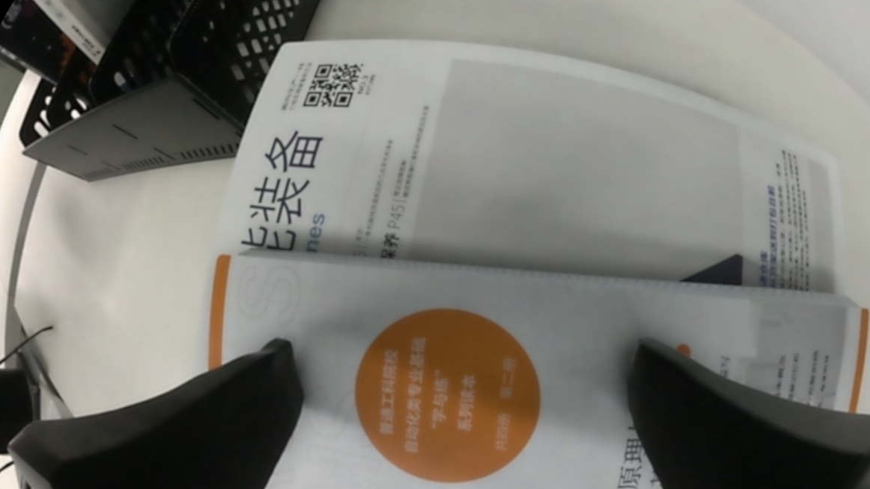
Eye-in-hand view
Move the end effector until it points at the surface at (156,90) — how far in each direction, sideways and vertical? Answer: 143 mm left and 98 mm up to line up with the surface at (156,90).
camera view, up or down, to get the fingers pointed at the black book stand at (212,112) Answer: Up from the camera's view.
fingers to the surface at (624,58) how far Answer: approx 215 mm
In the wrist-mounted camera's picture, how far above or below the tool's aim does the surface at (730,282) appear? Answer: That's 15 mm up, gripper frame.
Is the black book stand to the gripper's left or to its right? Answer: I'm going with left.
if the hand moves 64 mm straight ahead, does it still fall short of the black book stand
(Y/N) Answer: Y
Horizontal alignment with the surface at (730,282) requires moving which way, left or right? Answer: Right, that's it.
How far does the TCP still need to travel forward to reach the level of the surface at (156,90)? Answer: Roughly 54 mm ahead of the tips.
